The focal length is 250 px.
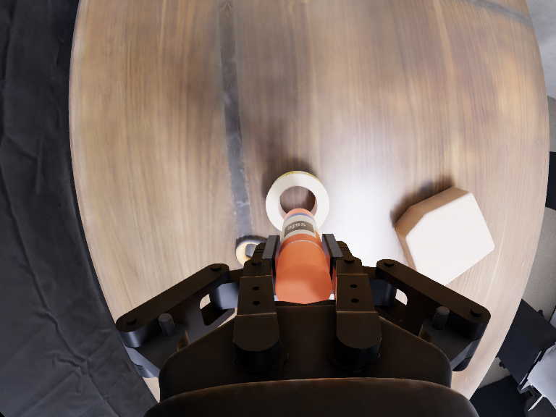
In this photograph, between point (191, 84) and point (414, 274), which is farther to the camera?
point (191, 84)

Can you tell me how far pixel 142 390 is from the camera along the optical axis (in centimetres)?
46.7

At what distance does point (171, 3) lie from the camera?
8.84 inches

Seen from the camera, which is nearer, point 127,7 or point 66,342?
point 127,7

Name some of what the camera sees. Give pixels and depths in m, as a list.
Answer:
- light pink beige block (437, 245): 0.235 m
- orange glue stick (305, 226): 0.161 m
- white tape roll (310, 182): 0.242 m

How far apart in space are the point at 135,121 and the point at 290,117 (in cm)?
19.0

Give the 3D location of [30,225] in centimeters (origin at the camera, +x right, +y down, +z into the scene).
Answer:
(-40.3, 2.8, 27.0)

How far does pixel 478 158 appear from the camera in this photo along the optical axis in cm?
24.5

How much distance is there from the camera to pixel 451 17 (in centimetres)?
20.3

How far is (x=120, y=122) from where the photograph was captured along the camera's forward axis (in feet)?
0.872

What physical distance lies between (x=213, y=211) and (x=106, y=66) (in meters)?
0.252

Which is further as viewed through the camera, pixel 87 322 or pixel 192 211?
pixel 87 322

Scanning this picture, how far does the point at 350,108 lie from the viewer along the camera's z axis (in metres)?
0.247

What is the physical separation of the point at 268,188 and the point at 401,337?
0.738 feet

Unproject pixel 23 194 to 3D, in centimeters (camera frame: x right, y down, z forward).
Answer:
(-40.6, -2.3, 25.8)

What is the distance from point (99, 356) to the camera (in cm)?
37.0

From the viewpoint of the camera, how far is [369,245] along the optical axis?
28.2 centimetres

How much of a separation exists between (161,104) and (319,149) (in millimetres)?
191
